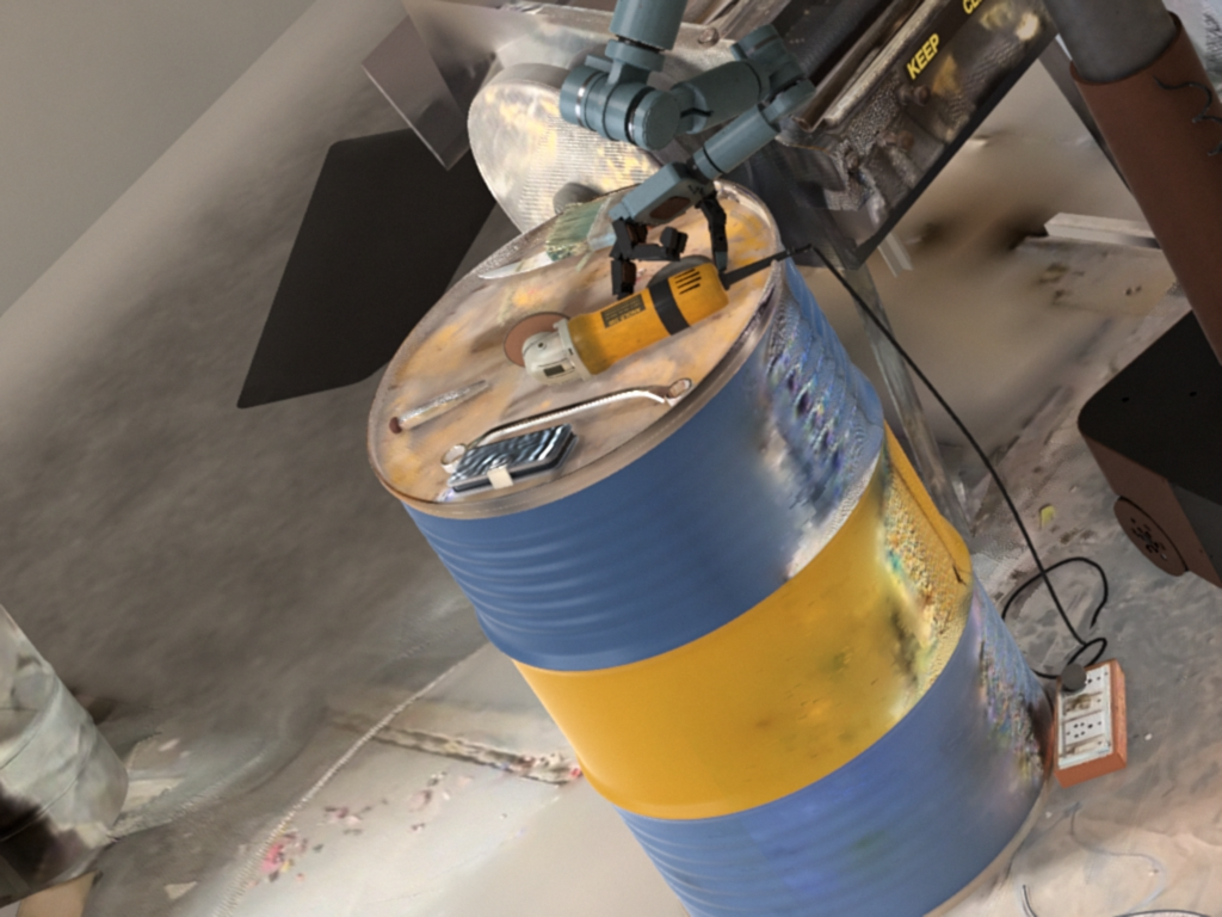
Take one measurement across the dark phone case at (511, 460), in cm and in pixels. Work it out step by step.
Actual size ≈ 16.8 cm
Endpoints: (448, 477), (575, 444)
Apparent size = √((575 - 448)² + (477 - 444)²) = 131 px
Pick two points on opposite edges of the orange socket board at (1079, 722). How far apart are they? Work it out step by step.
Actual size ≈ 10.2 cm
Endpoints: (1054, 722), (1126, 722)
Apparent size = 1126 - 1054 = 72 px
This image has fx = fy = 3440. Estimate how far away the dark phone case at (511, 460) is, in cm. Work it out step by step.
Depth = focal length · actual size / apparent size = 3440 · 16.8 / 131 = 441.2 cm
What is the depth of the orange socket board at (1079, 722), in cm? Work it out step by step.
Depth = focal length · actual size / apparent size = 3440 · 10.2 / 72 = 487.3 cm
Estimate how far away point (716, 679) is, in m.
4.44
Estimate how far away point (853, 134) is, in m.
4.75
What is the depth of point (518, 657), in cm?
454.1
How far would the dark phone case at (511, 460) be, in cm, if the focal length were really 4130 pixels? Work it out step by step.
Depth = focal length · actual size / apparent size = 4130 · 16.8 / 131 = 529.6 cm
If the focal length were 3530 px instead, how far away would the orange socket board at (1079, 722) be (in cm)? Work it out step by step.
Depth = focal length · actual size / apparent size = 3530 · 10.2 / 72 = 500.1 cm
